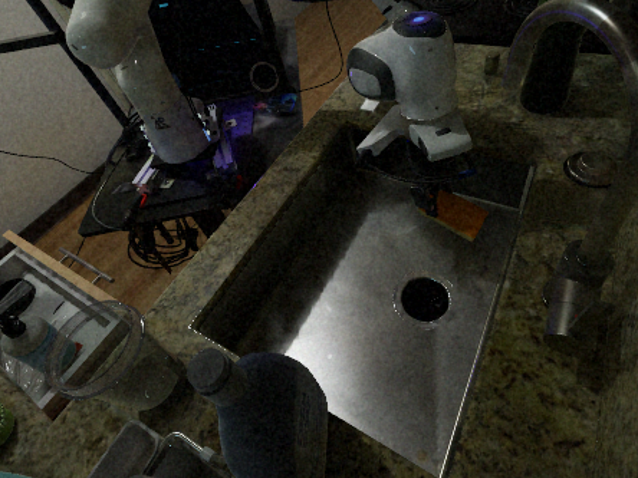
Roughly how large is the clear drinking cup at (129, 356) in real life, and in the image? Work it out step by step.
Actual size ≈ 16.6 cm
Edge pixels: (50, 342), (185, 366)
Size in pixels = √((185 − 50)² + (366 − 342)²) = 137 px
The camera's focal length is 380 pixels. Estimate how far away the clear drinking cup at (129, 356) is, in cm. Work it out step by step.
Depth = focal length × actual size / size in pixels = 380 × 16.6 / 137 = 46.0 cm
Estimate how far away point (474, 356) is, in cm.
61.5
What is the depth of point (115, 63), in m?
0.708
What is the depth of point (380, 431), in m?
0.571
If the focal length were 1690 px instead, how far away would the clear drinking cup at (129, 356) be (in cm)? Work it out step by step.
Depth = focal length × actual size / size in pixels = 1690 × 16.6 / 137 = 204.8 cm
